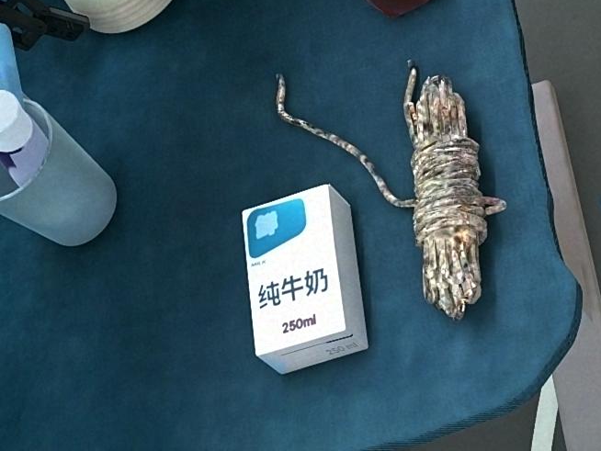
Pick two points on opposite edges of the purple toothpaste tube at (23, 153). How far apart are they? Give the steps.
Actual size ≈ 3.8 cm
Opposite edges: (9, 174), (40, 129)
Apparent size = √((40 − 9)² + (174 − 129)²) = 55 px
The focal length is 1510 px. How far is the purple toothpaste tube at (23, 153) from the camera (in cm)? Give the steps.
Distance = focal length × actual size / apparent size = 1510 × 3.8 / 55 = 104.3 cm
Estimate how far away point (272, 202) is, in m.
1.029
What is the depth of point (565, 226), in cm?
176.6
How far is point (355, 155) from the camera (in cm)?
106.4
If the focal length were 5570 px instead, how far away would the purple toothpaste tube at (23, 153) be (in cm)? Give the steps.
Distance = focal length × actual size / apparent size = 5570 × 3.8 / 55 = 384.8 cm
